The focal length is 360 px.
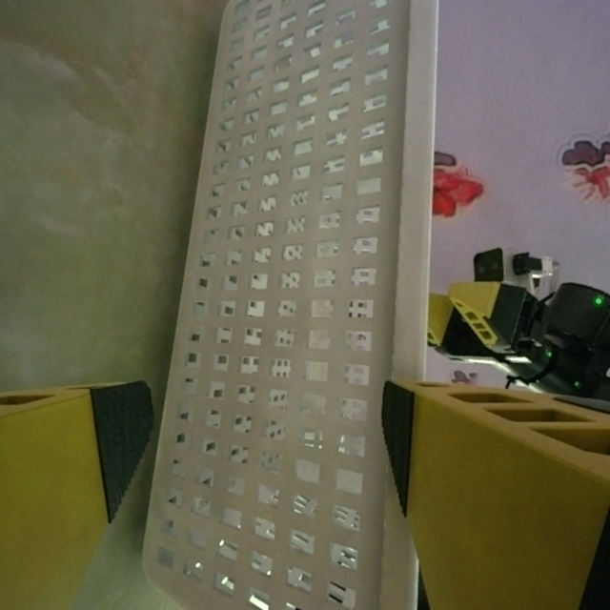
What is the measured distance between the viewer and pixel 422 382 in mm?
77

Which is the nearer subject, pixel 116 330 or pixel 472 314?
pixel 116 330

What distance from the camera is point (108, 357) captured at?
13.0cm

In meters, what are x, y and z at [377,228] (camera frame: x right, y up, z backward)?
(0.024, 0.025, -0.115)

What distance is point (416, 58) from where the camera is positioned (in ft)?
0.35

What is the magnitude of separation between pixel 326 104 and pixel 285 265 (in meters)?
0.06

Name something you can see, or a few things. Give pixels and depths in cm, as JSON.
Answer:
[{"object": "white plastic bin", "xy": [415, 38], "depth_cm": 10.7}]

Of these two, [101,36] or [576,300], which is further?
[576,300]

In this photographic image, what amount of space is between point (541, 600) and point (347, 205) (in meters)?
0.11

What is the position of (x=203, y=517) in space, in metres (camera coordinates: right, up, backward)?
(-0.036, -0.076, -0.128)

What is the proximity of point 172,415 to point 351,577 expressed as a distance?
0.09 m

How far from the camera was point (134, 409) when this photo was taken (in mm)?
81

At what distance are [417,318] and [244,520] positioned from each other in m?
0.09

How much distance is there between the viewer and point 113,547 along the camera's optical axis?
13.6 centimetres

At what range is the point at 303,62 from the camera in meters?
0.14

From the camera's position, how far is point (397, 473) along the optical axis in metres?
0.08

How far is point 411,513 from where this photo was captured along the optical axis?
70 mm

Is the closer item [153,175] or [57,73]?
[57,73]
